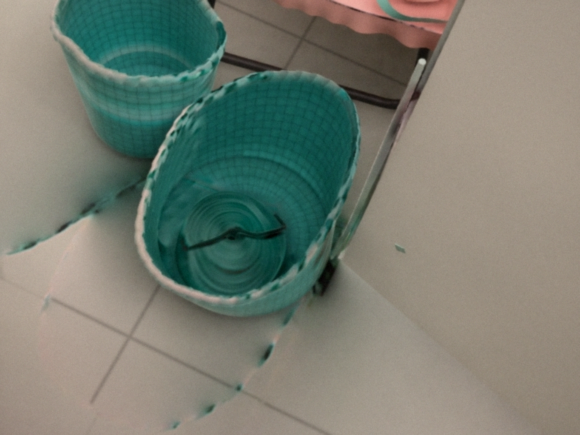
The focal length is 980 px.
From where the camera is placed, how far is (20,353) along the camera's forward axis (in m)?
1.387

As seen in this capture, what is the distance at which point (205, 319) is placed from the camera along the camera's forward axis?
1.438 m

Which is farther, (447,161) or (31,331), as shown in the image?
(31,331)

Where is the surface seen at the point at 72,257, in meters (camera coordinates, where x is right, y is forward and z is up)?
(-0.324, 1.458, -0.059)

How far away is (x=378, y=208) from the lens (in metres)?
1.317

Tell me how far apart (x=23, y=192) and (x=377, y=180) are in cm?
56.5

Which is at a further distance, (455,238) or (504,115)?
(455,238)

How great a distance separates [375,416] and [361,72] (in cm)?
58.9

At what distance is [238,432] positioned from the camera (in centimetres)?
137.0

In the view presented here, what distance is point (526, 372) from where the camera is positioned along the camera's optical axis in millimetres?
1332

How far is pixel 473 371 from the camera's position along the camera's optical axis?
1435mm

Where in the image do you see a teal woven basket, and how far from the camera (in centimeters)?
(300, 143), 151.7 centimeters

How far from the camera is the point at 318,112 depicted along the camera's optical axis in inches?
57.67

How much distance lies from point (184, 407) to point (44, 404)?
0.193m

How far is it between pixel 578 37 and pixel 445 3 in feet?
1.652

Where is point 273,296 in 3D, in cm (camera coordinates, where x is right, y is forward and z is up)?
(-2.4, 136.4, -11.0)

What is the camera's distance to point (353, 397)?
4.623 ft

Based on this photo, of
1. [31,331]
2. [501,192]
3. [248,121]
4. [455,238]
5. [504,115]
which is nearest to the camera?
[504,115]
